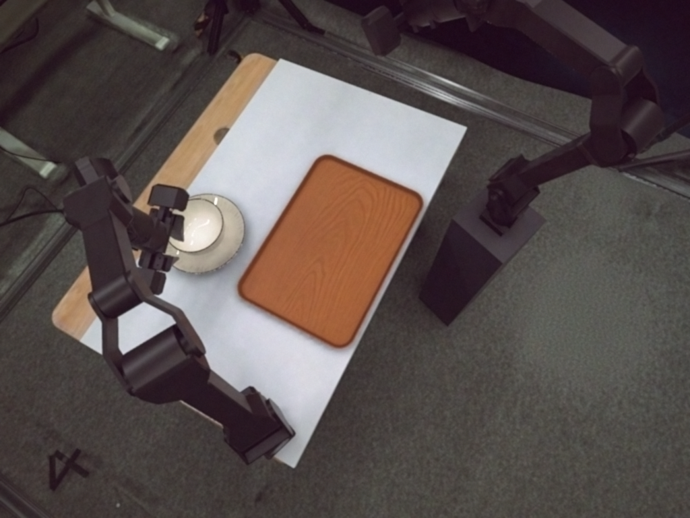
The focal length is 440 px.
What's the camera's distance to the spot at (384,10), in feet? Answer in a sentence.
The z-distance from the camera to the spot at (384,10) is 2.2 feet.
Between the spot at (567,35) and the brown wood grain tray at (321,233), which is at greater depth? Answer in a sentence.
Comparing the spot at (567,35) with the brown wood grain tray at (321,233), the object at greater depth is the brown wood grain tray at (321,233).
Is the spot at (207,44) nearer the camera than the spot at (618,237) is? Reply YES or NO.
NO
